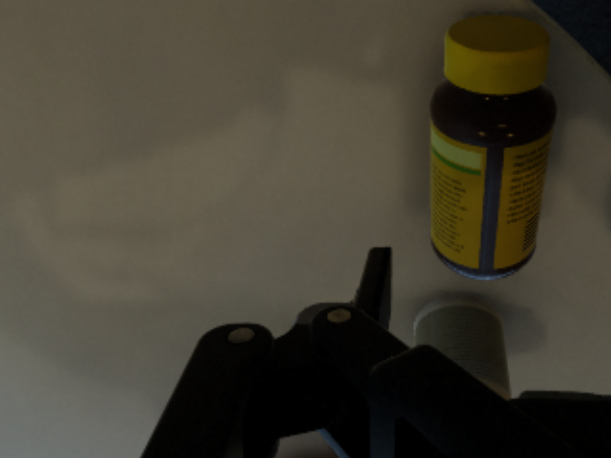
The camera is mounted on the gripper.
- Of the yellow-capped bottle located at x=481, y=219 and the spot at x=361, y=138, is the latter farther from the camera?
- yes
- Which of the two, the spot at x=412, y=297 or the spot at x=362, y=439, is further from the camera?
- the spot at x=412, y=297
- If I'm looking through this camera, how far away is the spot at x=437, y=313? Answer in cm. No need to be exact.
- 30 cm
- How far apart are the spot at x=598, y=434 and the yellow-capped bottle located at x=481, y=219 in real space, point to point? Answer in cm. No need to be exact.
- 14 cm
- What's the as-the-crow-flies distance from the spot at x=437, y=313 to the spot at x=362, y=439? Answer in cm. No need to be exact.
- 20 cm
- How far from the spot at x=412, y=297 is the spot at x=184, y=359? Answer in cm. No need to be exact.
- 17 cm
